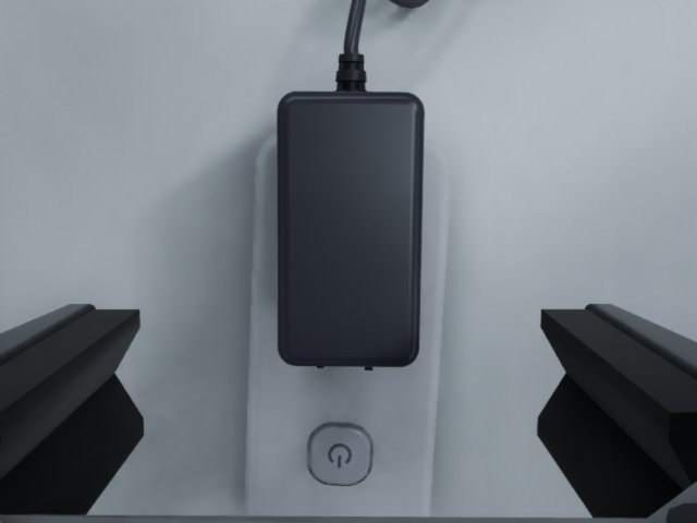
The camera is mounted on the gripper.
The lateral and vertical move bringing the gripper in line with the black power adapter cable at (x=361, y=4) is 4 millimetres to the right and 71 millimetres up.
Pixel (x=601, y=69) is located 137 millimetres from the end effector's fingertips.
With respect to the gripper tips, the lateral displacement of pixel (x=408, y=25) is 19 millimetres to the right.
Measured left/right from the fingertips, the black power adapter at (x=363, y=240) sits 4 millimetres to the right.
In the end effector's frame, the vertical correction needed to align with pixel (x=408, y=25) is 73 millimetres up.
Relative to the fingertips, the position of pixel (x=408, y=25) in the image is higher.
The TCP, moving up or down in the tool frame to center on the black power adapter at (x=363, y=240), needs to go 19 millimetres up.
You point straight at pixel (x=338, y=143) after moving 1 millimetre to the left and 38 millimetres up.
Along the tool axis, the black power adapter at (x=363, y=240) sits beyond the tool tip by 20 millimetres.
